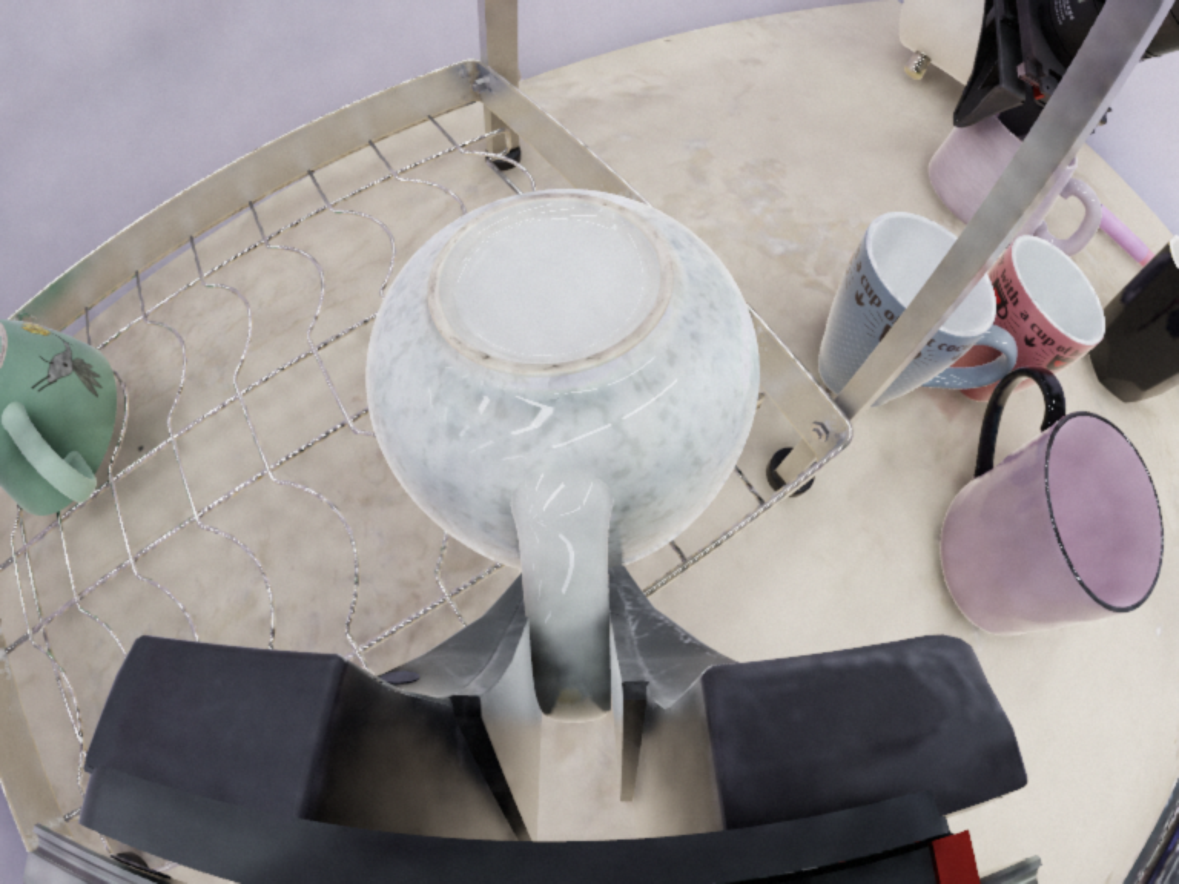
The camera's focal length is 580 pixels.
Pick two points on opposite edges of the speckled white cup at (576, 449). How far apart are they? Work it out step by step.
Real size ~ 8.2 cm
Endpoints: (368, 344), (701, 513)
Size in the image = sqrt((701 - 368)**2 + (513 - 344)**2) = 373 px
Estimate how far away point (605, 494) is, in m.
0.11
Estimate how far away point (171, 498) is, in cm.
24.6
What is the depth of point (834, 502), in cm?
26.5
